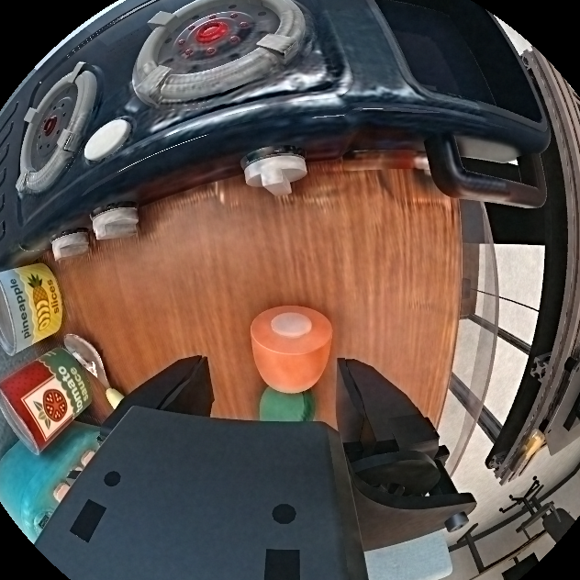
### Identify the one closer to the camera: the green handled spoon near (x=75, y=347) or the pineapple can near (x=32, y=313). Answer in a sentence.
Between the green handled spoon near (x=75, y=347) and the pineapple can near (x=32, y=313), the one closer to the camera is the pineapple can.

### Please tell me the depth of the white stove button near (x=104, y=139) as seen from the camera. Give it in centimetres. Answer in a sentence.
The white stove button near (x=104, y=139) is at a depth of 7.5 cm.

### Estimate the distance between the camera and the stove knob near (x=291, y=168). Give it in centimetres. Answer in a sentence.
The camera sees the stove knob near (x=291, y=168) at a depth of 9.1 cm.

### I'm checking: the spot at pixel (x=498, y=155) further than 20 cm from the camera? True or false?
false

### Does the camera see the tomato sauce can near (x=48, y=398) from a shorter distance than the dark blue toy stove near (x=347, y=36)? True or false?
false

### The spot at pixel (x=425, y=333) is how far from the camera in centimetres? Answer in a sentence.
The estimated depth of the spot at pixel (x=425, y=333) from the camera is 13.2 cm.

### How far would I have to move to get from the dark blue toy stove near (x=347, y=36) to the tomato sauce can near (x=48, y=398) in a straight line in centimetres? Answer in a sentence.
Between the dark blue toy stove near (x=347, y=36) and the tomato sauce can near (x=48, y=398), the distance is 28.8 cm.

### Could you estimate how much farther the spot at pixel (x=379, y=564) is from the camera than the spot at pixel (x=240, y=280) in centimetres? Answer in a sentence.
The depth offset of the spot at pixel (x=379, y=564) relative to the spot at pixel (x=240, y=280) is 5.3 cm.

